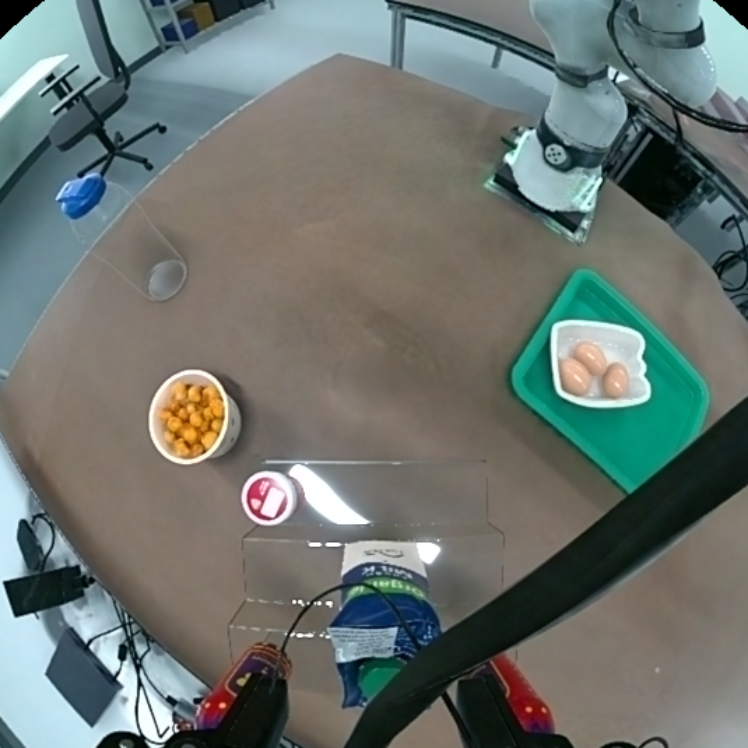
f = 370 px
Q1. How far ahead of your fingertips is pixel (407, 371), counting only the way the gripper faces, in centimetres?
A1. 33.8 centimetres along the approach axis.

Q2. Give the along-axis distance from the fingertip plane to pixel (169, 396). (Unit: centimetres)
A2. It's 28.4 centimetres.

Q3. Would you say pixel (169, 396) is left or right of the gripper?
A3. Pixel (169, 396)? left.

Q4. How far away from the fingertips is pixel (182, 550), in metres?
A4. Around 0.433 metres to pixel (182, 550).

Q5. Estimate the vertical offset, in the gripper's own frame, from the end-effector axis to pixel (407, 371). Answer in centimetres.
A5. The up/down offset of pixel (407, 371) from the tool axis, in the gripper's frame, is 22.6 centimetres up.

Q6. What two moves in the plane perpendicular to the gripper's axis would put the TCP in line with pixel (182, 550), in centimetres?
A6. It's 27.6 centimetres to the left and 2.7 centimetres down.

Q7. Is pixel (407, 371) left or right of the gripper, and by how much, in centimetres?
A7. Just about 4.1 centimetres to the right.

